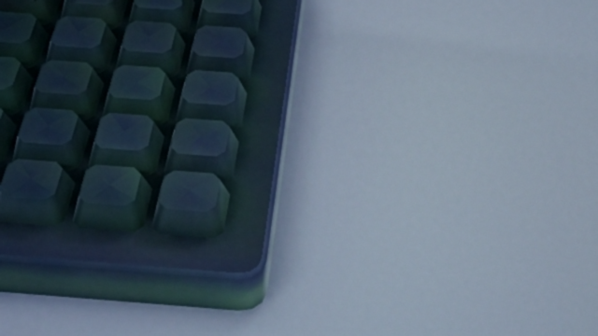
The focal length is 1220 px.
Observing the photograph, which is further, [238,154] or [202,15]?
[202,15]

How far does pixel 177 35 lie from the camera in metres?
0.326

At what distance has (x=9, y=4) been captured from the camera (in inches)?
13.16

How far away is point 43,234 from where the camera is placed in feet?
0.936

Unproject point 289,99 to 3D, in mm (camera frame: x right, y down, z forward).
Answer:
(-3, -18, 322)

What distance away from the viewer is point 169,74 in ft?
1.057

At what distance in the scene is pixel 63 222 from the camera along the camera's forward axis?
28.8cm

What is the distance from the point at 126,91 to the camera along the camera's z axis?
309 millimetres

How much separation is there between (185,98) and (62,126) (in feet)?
0.103

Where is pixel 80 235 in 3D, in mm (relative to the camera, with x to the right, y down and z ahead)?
(-51, 16, 285)

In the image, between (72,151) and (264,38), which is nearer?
(72,151)

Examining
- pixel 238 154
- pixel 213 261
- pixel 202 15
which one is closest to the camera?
pixel 213 261

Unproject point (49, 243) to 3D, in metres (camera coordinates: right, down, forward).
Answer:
(-0.058, 0.018, 0.284)

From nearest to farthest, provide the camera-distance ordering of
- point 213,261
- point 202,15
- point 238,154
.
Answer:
point 213,261, point 238,154, point 202,15

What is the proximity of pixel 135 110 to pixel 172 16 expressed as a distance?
36 mm

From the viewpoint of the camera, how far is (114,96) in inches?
12.11

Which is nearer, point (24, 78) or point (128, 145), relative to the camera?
point (128, 145)

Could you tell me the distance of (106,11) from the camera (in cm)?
33.3

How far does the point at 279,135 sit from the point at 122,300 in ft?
0.190

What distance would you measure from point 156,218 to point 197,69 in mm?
52

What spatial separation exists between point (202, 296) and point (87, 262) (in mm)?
28

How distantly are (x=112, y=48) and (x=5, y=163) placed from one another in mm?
48

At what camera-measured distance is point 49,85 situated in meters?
0.310
